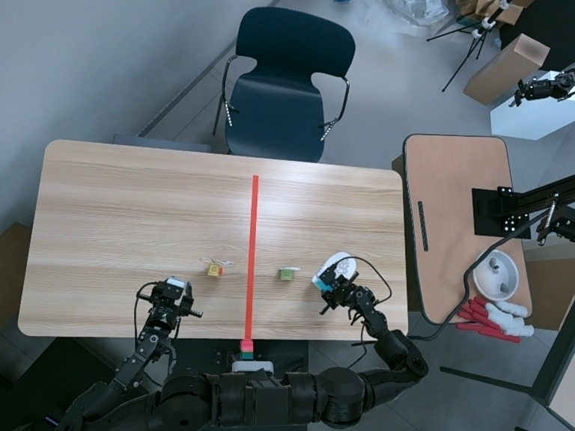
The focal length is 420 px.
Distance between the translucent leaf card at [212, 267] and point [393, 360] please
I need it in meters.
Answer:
Straight line: 0.58 meters.
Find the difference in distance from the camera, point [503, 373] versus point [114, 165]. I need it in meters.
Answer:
The gap is 0.91 meters.
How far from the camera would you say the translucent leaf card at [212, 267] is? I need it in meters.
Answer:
About 1.28 meters.
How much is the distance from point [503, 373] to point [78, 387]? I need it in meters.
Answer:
Looks like 2.10 meters.
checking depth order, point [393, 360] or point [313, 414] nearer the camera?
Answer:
Point [313, 414] is in front.
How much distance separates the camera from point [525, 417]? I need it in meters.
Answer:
The camera is 2.24 meters from point [525, 417].
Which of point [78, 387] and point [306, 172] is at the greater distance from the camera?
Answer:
The farther one is point [78, 387].
